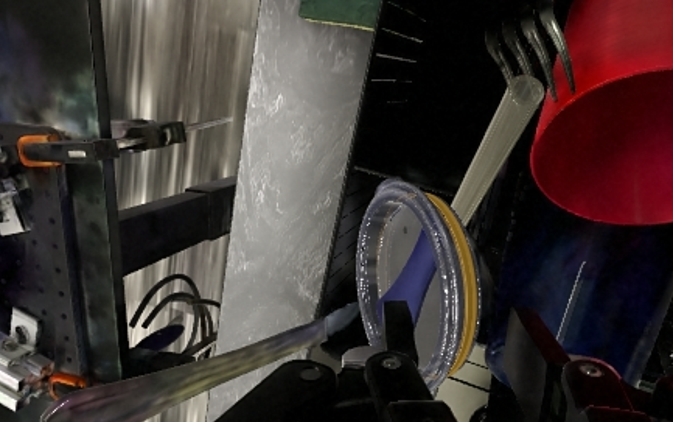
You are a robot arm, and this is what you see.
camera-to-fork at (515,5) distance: 0.197 m
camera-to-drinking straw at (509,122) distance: 0.159 m
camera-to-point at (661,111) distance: 0.232 m
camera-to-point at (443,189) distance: 0.230 m
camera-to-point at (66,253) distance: 0.550 m
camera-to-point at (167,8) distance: 1.401 m
